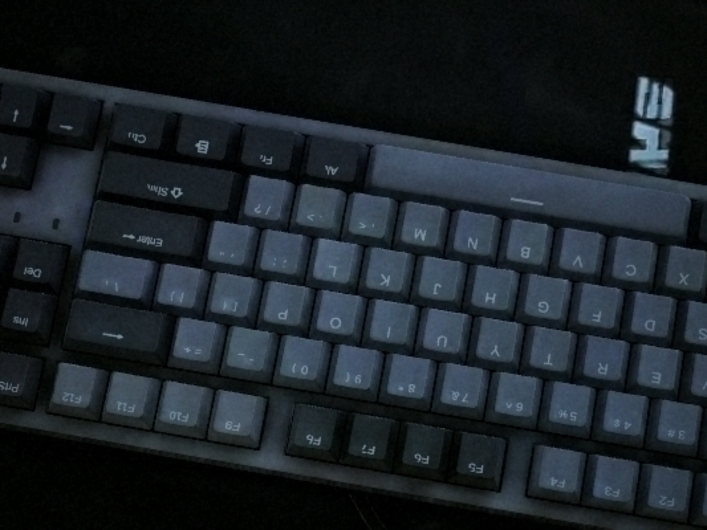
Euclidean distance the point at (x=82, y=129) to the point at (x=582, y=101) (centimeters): 18.7
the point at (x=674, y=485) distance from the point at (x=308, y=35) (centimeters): 22.2
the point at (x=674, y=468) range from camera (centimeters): 88.4
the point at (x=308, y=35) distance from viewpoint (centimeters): 94.6
